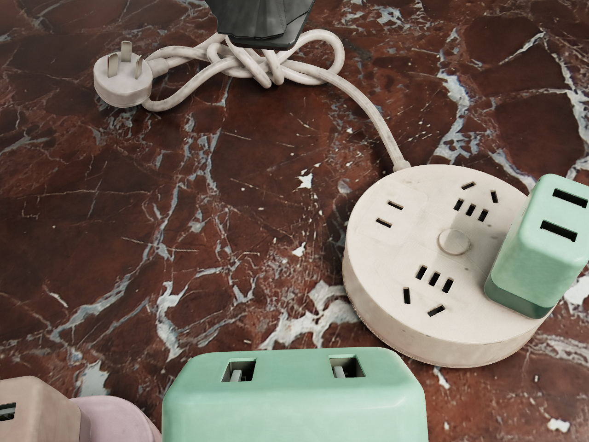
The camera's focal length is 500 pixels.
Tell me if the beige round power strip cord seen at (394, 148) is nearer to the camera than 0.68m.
Yes
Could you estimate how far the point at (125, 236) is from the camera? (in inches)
That's 10.9in.
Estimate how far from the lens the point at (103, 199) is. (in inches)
Roughly 11.6in.
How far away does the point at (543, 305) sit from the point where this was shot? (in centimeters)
I'd say 19.9cm.
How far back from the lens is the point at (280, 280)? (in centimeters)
Roughly 25.9cm.
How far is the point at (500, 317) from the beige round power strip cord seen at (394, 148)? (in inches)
Around 4.6in, point to point.
